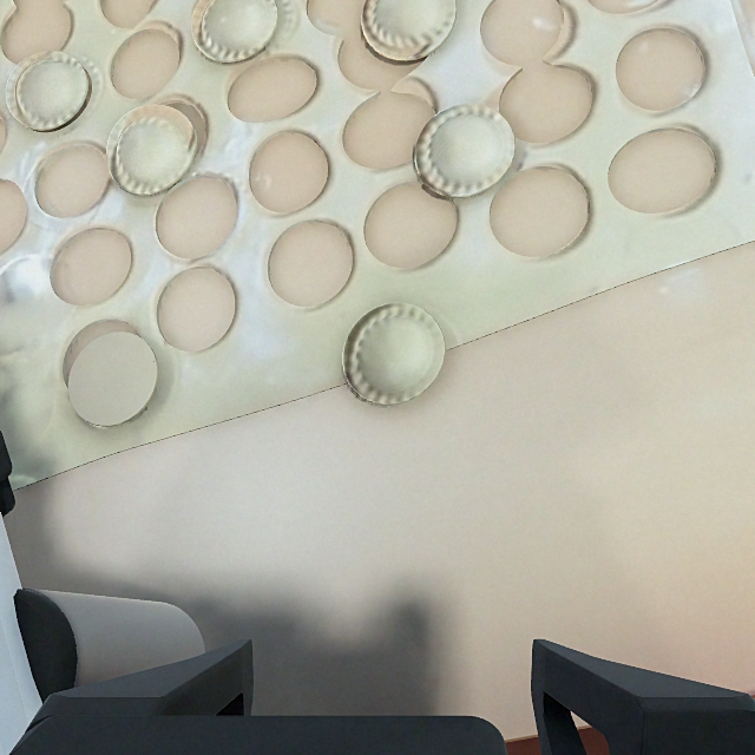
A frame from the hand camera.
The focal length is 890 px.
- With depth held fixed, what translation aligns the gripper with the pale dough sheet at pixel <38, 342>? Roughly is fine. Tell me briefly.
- Correction is 0.17 metres to the left and 0.04 metres up.
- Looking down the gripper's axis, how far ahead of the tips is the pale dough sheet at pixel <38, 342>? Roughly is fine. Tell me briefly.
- Approximately 0.24 metres.
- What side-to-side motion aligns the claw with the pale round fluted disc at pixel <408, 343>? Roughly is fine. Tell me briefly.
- 0.01 metres to the right.
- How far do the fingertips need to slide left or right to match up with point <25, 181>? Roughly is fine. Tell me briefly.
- Probably 0.19 metres to the left.
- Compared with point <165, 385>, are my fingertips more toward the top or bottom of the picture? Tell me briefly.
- The fingertips are closer to the bottom edge than point <165, 385>.
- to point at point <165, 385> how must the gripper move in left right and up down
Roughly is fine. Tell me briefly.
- It needs 0.10 metres to the left and 0.02 metres up.
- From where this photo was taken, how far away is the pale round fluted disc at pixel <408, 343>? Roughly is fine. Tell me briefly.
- The camera is 0.39 metres from the pale round fluted disc at pixel <408, 343>.
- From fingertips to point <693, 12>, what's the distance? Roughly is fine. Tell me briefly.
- 0.34 metres, roughly.
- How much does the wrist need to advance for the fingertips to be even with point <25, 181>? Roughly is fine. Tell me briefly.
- Around 0.29 metres to go.
